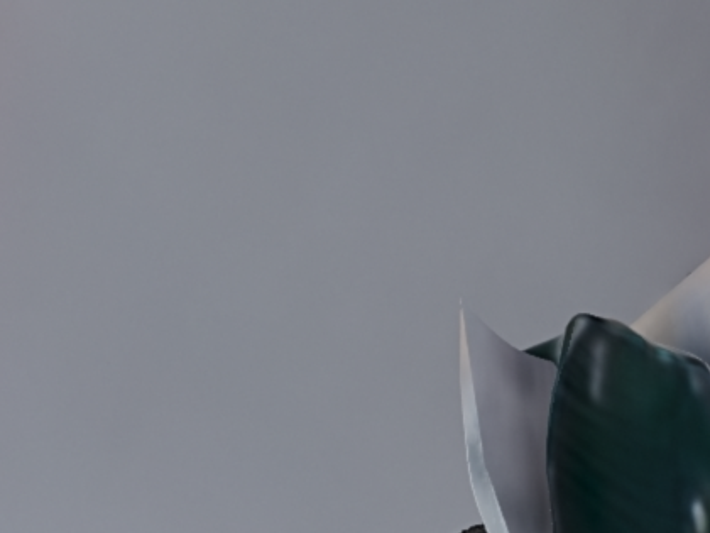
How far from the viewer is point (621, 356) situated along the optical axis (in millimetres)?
517

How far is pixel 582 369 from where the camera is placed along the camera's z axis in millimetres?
508

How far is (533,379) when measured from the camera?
20.57 inches

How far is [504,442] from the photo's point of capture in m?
0.500

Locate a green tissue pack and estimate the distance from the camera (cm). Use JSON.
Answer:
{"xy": [597, 518], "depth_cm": 47.8}

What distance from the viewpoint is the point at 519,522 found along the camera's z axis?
48.6 centimetres

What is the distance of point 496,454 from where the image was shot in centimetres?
49.4

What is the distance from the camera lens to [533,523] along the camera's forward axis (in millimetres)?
487
